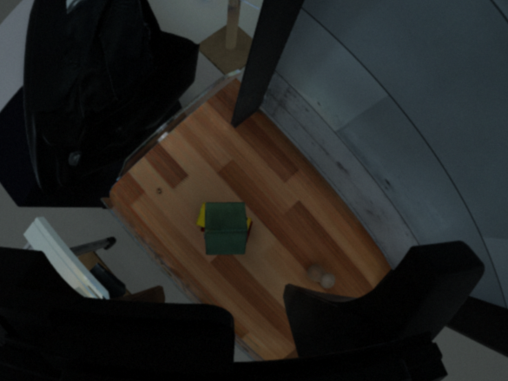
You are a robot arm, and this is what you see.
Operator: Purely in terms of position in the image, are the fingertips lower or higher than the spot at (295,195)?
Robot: lower
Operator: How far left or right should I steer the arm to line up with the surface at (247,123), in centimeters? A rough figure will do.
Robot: right: 4
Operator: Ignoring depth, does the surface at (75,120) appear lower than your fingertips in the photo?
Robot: no
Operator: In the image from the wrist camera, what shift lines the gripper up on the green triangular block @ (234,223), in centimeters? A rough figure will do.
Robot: right: 1, up: 1
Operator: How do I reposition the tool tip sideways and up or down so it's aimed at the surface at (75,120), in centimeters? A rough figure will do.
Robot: left: 23, up: 3
